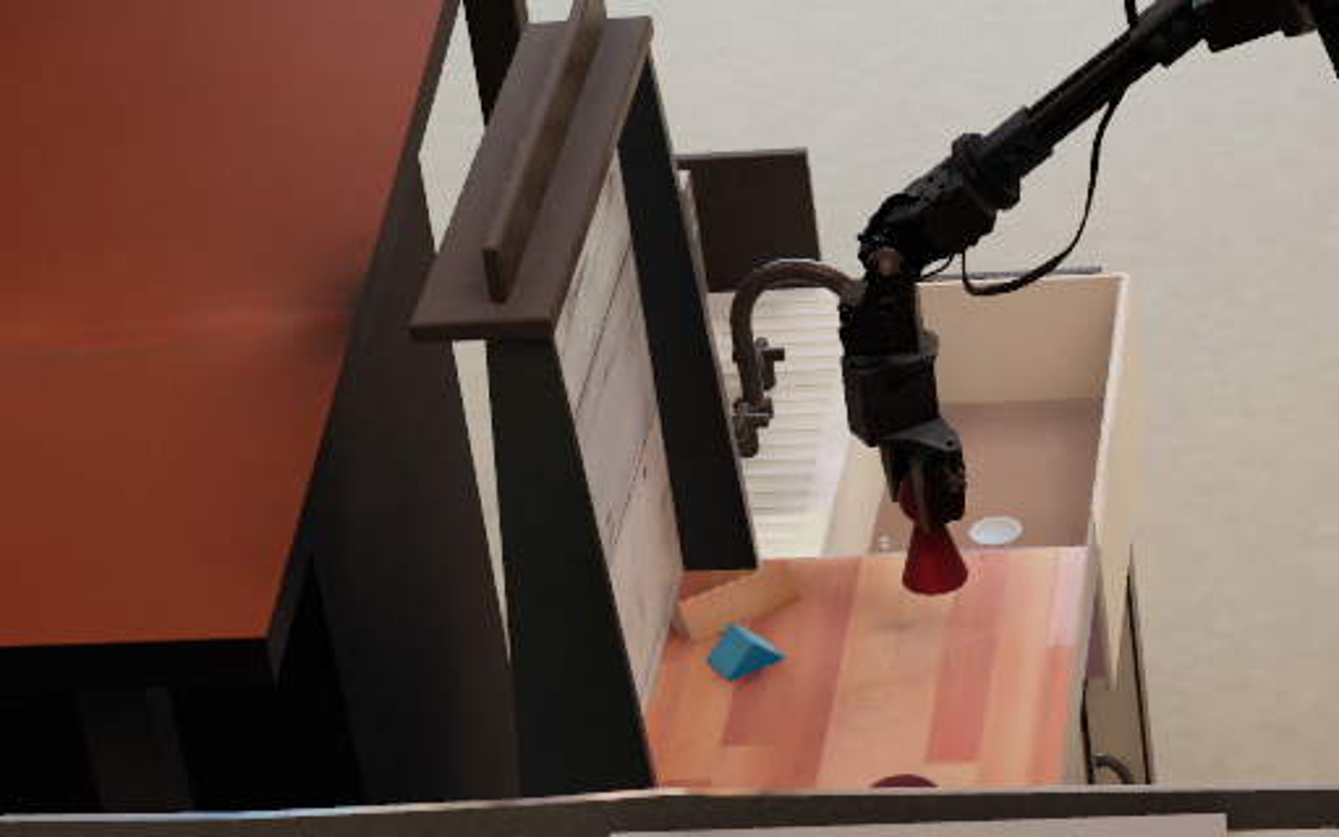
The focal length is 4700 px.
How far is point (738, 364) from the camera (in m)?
2.971
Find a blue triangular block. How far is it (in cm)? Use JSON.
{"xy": [744, 655], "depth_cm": 272.9}
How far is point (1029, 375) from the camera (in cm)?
314.2
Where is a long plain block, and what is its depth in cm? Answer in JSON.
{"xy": [762, 587], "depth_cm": 279.0}
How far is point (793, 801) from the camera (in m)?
2.313
